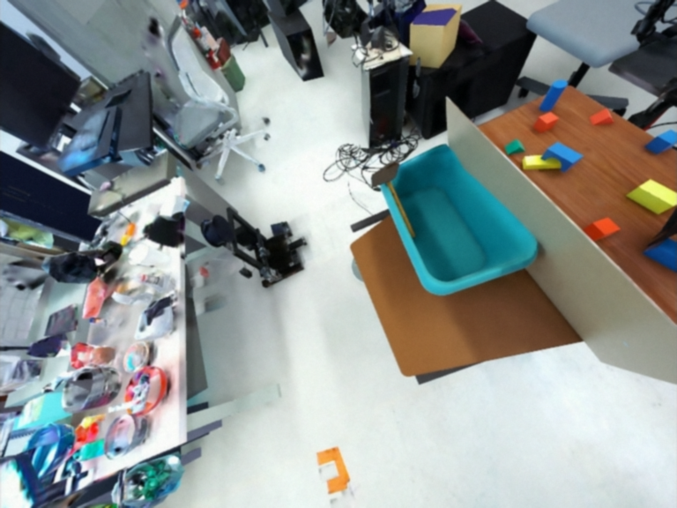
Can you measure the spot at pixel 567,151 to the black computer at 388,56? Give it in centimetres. 117.3 centimeters
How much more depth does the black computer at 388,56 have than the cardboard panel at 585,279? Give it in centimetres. 86.4 centimeters
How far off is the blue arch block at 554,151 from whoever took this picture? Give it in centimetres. 49.5 centimeters
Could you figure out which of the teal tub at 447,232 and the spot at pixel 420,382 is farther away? The teal tub at 447,232
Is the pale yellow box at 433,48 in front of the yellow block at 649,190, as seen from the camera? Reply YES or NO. NO
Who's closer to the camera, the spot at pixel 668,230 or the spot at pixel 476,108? The spot at pixel 668,230
